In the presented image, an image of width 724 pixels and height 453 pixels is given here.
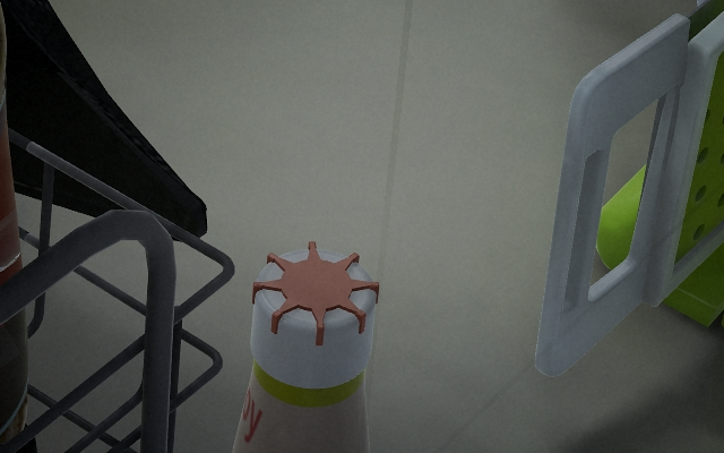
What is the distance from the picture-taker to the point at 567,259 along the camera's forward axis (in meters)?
0.820

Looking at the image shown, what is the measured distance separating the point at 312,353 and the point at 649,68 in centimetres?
20.9

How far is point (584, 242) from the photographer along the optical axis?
824mm

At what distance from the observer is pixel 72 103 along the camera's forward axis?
27.22 inches

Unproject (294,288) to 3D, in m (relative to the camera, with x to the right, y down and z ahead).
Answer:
(-0.016, 0.015, 0.632)

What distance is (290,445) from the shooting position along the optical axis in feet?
2.135

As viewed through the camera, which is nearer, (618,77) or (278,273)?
(278,273)

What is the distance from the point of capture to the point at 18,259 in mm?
479

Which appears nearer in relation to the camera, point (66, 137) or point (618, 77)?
point (66, 137)

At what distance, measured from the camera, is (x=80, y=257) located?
42.6 cm

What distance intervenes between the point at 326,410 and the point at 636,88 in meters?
0.198

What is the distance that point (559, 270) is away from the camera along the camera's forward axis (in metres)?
0.822

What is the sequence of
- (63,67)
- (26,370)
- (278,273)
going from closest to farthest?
(26,370), (278,273), (63,67)

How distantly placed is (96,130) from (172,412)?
21.1 cm

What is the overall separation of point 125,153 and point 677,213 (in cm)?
22.3

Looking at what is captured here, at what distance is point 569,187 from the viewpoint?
80.2 centimetres

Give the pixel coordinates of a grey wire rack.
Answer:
(60, 263)

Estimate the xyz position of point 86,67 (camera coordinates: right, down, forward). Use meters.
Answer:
(-0.073, -0.042, 0.696)
